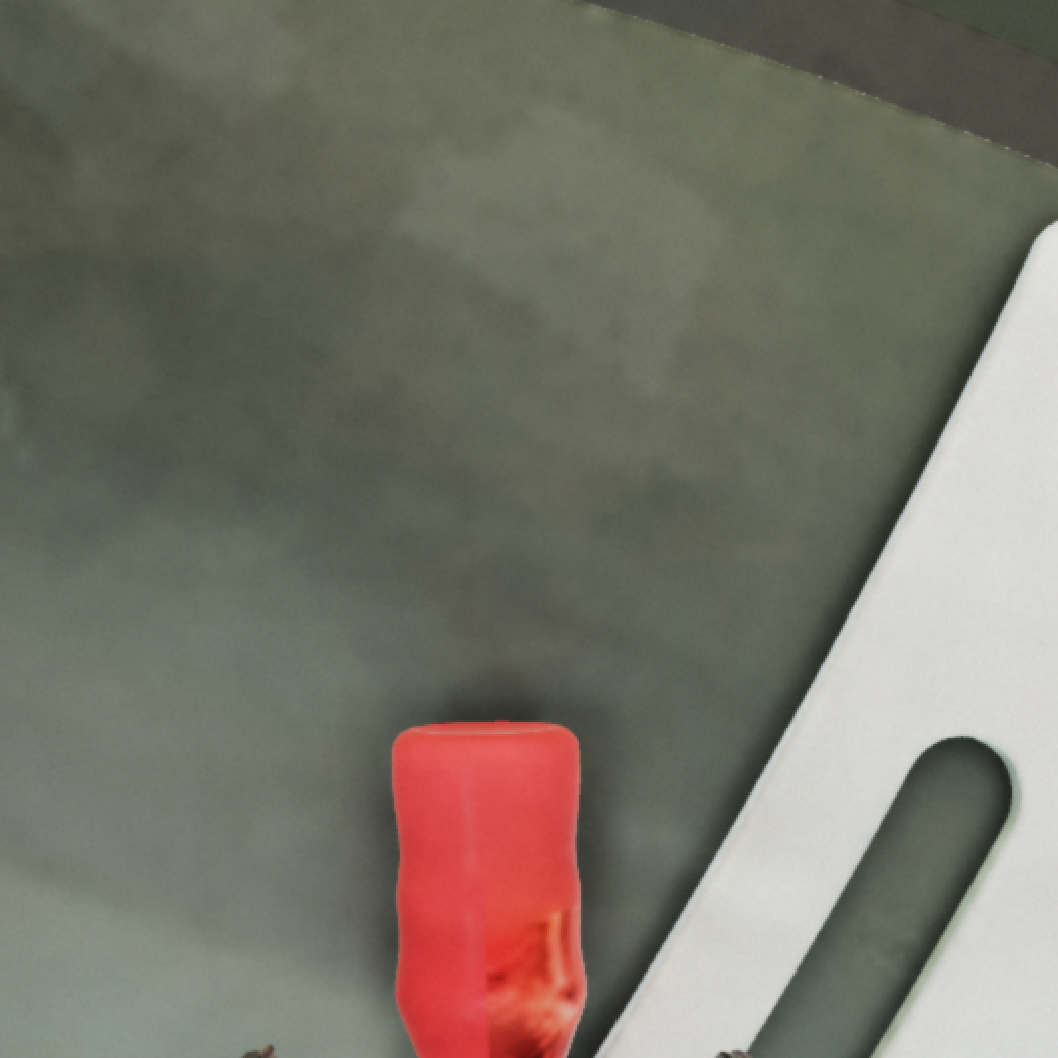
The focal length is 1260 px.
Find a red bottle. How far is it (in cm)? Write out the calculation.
Pixel: (483, 791)
Endpoints: (400, 950), (581, 947)
Span in pixels = √((581 − 400)² + (950 − 947)²) = 181 px
Real span ≈ 2.8 cm
Distance from the camera = focal length × real span / span in pixels = 1260 × 2.8 / 181 = 19.5 cm
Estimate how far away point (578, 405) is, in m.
0.216
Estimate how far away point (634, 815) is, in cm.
21.1
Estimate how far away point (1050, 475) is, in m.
0.208
